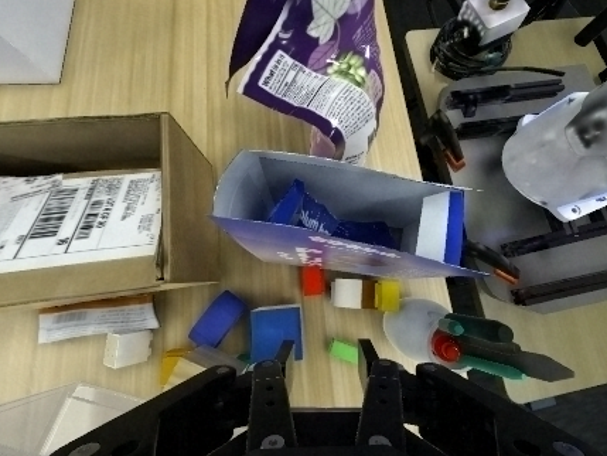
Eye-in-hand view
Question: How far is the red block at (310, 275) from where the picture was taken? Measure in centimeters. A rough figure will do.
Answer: 28 cm

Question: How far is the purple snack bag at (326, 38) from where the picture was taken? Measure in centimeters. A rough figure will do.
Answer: 25 cm

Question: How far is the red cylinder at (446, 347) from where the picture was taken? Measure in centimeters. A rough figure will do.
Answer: 17 cm

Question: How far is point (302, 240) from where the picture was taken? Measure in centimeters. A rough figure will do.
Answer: 17 cm

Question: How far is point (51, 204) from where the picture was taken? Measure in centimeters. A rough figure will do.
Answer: 26 cm

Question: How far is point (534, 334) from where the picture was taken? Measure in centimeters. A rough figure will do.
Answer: 35 cm

